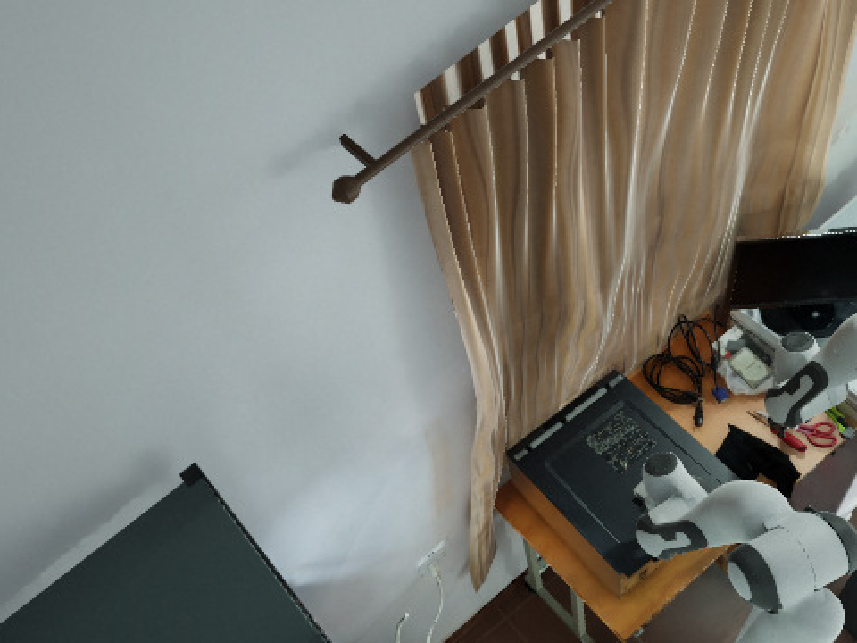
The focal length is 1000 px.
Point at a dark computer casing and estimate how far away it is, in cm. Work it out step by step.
Pixel: (565, 472)
Edge pixels: (574, 522), (678, 424)
Size in the image = sqrt((678 - 574)**2 + (522 - 424)**2) = 143 px
True size ~ 36.1 cm
Distance from the camera = focal length * true size / size in the image = 1000 * 36.1 / 143 = 252.4 cm
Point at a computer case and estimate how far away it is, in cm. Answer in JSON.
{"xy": [531, 488], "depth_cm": 249.9}
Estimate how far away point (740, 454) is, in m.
2.526
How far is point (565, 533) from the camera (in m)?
2.481
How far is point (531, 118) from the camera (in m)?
1.621
